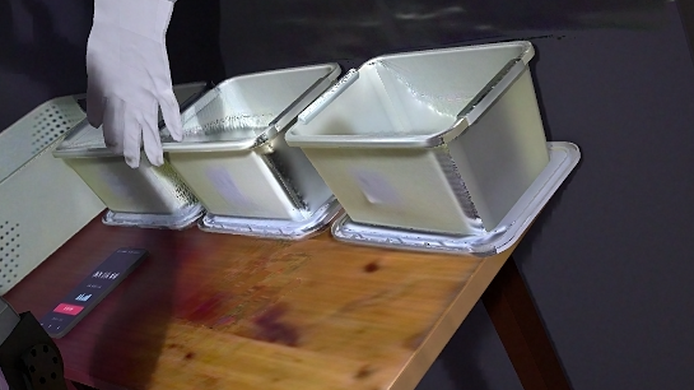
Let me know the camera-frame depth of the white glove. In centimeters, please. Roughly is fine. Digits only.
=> 100
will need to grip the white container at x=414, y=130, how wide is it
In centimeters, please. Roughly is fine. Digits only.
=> 24
